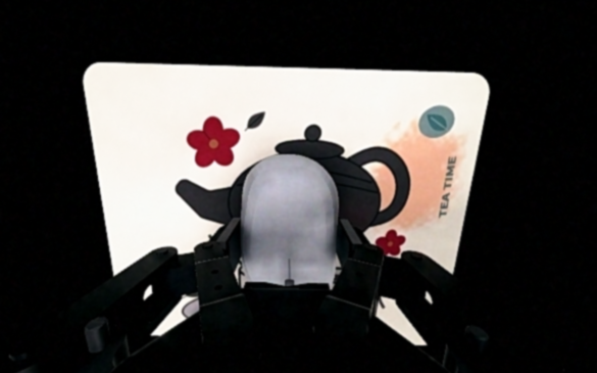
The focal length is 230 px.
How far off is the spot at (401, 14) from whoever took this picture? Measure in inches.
5.6 inches
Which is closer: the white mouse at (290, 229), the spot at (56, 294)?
the white mouse at (290, 229)
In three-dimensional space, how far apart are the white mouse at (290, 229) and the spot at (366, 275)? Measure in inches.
2.1 inches
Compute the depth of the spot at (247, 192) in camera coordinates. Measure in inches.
5.1 inches
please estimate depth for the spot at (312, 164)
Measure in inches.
5.1 inches
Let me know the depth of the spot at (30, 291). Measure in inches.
7.0 inches
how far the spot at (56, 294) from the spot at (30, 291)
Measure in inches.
0.8 inches
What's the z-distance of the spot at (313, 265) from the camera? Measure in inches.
5.3 inches
